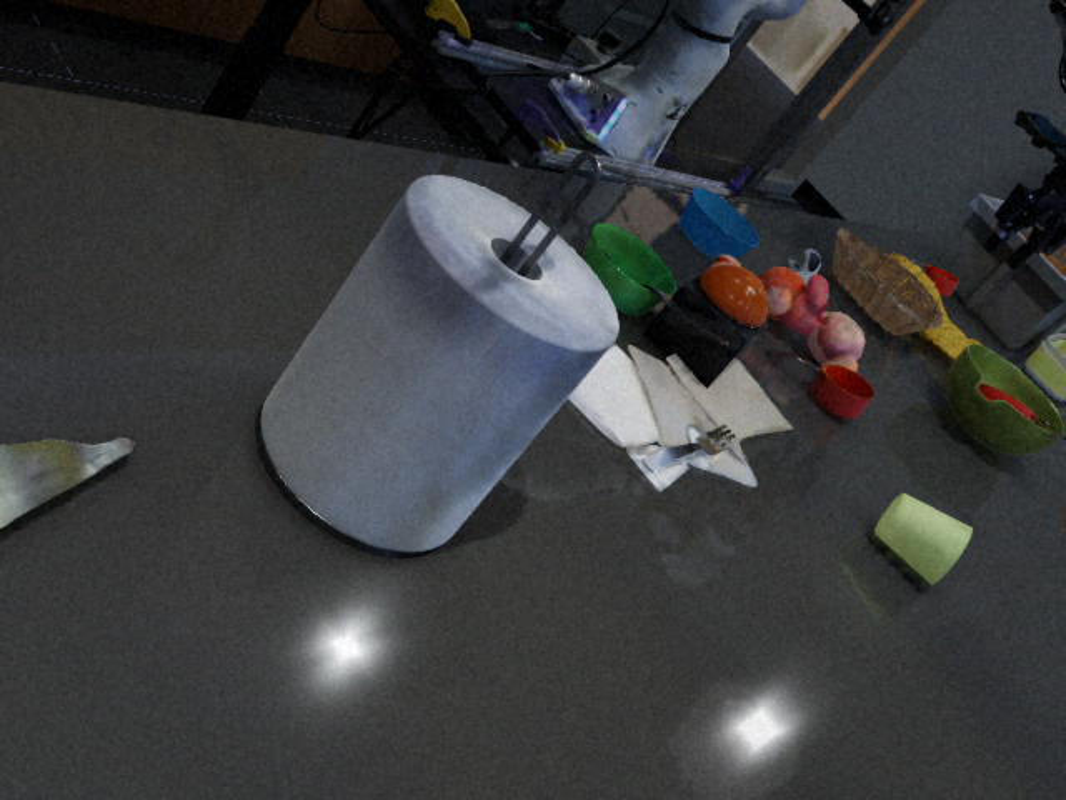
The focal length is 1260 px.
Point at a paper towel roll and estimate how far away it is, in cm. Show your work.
Location: (342, 435)
Endpoints: (311, 509), (544, 224)
Span in pixels = √((544 - 311)² + (509 - 224)²) = 368 px
True span ≈ 25.9 cm
Distance from the camera = focal length × true span / span in pixels = 1260 × 25.9 / 368 = 88.7 cm
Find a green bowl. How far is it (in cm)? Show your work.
Location: (1020, 432)
Endpoints: (954, 361), (1042, 449)
Span in pixels = √((1042 - 954)² + (449 - 361)²) = 124 px
True span ≈ 17.6 cm
Distance from the camera = focal length × true span / span in pixels = 1260 × 17.6 / 124 = 178.8 cm
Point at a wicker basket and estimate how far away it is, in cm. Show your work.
Location: (888, 302)
Endpoints: (836, 240), (925, 329)
Span in pixels = √((925 - 836)² + (329 - 240)²) = 126 px
True span ≈ 19.9 cm
Distance from the camera = focal length × true span / span in pixels = 1260 × 19.9 / 126 = 199.0 cm
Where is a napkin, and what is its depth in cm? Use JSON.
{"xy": [730, 404], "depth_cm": 142.0}
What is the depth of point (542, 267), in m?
0.859
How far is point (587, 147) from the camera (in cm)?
198.5
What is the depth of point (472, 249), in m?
0.813
